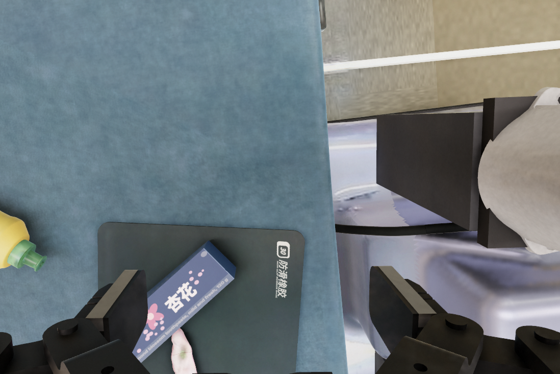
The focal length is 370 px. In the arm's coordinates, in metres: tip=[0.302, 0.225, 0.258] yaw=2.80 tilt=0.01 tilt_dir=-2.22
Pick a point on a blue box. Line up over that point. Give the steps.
Blue box: at (178, 286)
Going straight down, the gripper lands at: (251, 174)
Offset right in the picture ≈ -0.085 m
Offset up in the picture ≈ -0.117 m
Picture right, in the arm's axes = (cos(yaw), sin(yaw)) = (cos(2.80), sin(2.80)) = (-0.942, 0.335)
Picture up, in the arm's axes = (-sin(yaw), cos(yaw)) = (-0.335, -0.942)
Move = offset right · picture right + offset up · picture up = -0.085 · (-0.942, 0.335) + (-0.117) · (-0.335, -0.942) = (0.119, 0.082) m
Goal = tip + move = (0.302, 0.225) + (0.119, 0.082) = (0.421, 0.307) m
Distance to move = √(0.119² + 0.082²) = 0.145 m
Lined up already (within 0.02 m)? 0.145 ≥ 0.02, so no
